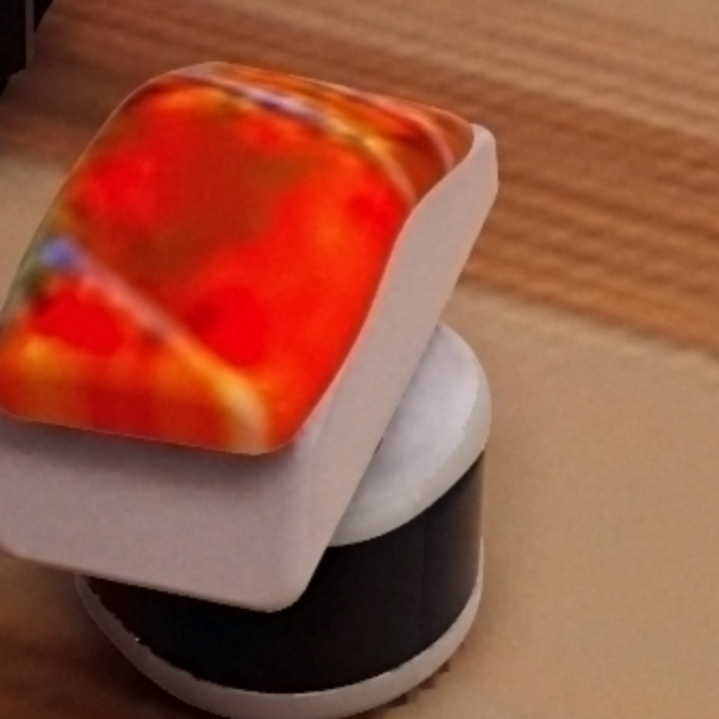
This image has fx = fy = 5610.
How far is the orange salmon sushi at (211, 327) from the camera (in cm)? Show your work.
Real size ≈ 5.0 cm
Edge pixels: (96, 576), (326, 82)
Apparent size = √((326 - 96)² + (576 - 82)²) = 545 px
Depth = focal length · real size / apparent size = 5610 · 5.0 / 545 = 51.5 cm
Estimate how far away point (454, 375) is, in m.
0.502
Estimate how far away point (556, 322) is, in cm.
55.0
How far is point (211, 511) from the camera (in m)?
0.478
